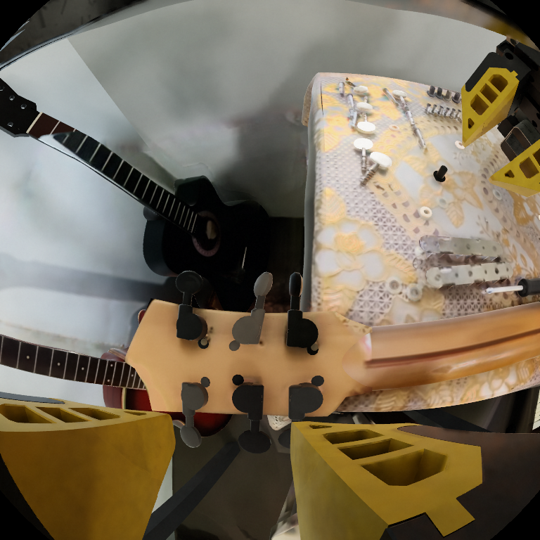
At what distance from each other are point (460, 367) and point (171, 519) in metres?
0.562

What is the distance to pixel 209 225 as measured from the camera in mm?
697

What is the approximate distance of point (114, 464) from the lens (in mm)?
32

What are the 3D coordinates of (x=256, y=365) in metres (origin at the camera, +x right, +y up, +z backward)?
(-0.008, -0.058, -0.137)

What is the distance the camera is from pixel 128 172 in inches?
14.69

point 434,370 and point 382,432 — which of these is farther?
point 434,370

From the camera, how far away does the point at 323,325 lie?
0.144m

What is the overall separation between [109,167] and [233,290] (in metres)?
0.493

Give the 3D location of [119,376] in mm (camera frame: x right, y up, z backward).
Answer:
(-275, -194, -348)

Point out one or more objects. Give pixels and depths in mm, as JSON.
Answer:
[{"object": "black handled screwdriver", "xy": [524, 287], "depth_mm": 126}, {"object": "black acoustic guitar", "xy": [240, 230], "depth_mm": 750}, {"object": "black jointed hardware", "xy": [252, 441], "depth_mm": 116}, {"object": "perforated silver plate", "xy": [434, 274], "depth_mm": 151}]

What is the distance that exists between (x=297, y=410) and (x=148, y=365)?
0.100 m

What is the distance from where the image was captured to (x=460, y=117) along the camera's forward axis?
20.3cm

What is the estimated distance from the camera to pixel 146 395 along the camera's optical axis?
40.8 cm

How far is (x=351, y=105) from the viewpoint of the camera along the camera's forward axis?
0.222 m

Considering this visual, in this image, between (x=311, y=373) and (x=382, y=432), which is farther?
(x=311, y=373)

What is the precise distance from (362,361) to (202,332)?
3.91 inches

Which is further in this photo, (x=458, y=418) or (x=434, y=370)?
(x=458, y=418)

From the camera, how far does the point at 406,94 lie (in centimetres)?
21.8
